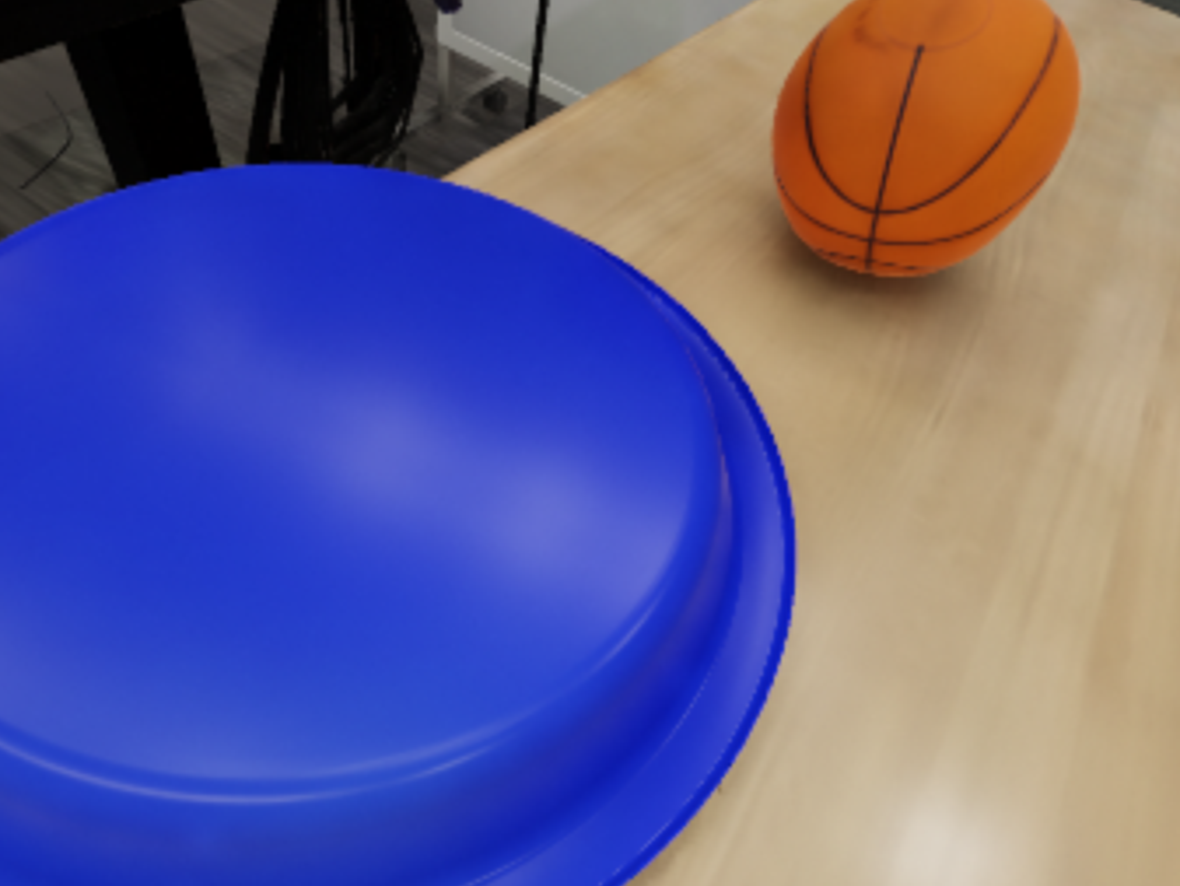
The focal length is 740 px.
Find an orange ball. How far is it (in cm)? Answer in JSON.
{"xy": [919, 162], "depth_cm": 20.2}
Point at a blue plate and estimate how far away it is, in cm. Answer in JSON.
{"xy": [124, 691], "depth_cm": 11.4}
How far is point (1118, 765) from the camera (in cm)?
16.4
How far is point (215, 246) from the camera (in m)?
0.175
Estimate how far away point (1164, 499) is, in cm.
21.7
